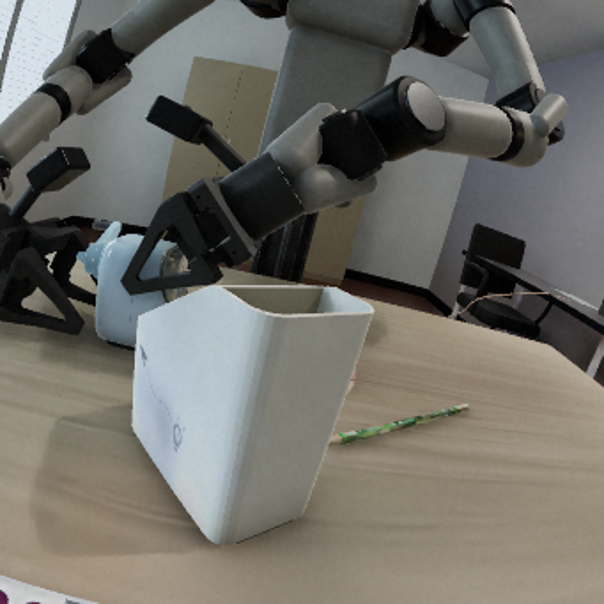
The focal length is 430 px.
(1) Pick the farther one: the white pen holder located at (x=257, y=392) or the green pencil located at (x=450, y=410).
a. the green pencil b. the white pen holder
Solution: a
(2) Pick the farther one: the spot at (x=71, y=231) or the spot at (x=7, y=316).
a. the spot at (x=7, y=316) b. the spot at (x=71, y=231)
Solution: b
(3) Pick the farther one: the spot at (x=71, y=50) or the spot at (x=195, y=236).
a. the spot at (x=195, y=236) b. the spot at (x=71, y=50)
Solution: b
